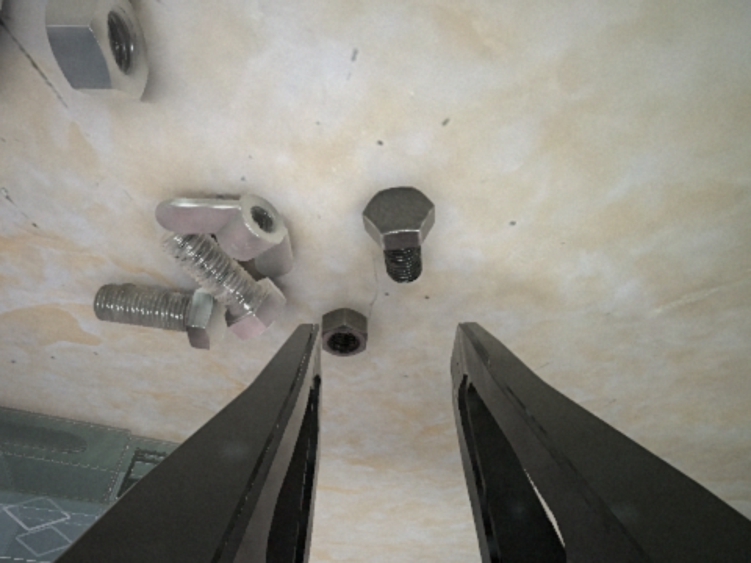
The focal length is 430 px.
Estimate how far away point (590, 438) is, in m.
0.064
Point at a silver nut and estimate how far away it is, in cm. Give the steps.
Pixel: (97, 57)
Edges: (52, 49), (146, 49)
Apparent span = 146 - 52 = 94 px
True span: about 2.4 cm
Depth = focal length * true span / apparent span = 430 * 2.4 / 94 = 11.0 cm
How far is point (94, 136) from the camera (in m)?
0.138
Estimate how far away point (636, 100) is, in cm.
13.0
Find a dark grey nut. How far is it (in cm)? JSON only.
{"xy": [349, 341], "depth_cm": 20.0}
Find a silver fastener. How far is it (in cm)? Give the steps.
Pixel: (233, 224)
Edges: (182, 198), (290, 249)
Apparent span = sqrt((290 - 182)^2 + (249 - 198)^2) = 119 px
True span: about 4.1 cm
Depth = focal length * true span / apparent span = 430 * 4.1 / 119 = 14.8 cm
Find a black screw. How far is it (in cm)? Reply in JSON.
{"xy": [401, 211], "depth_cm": 14.1}
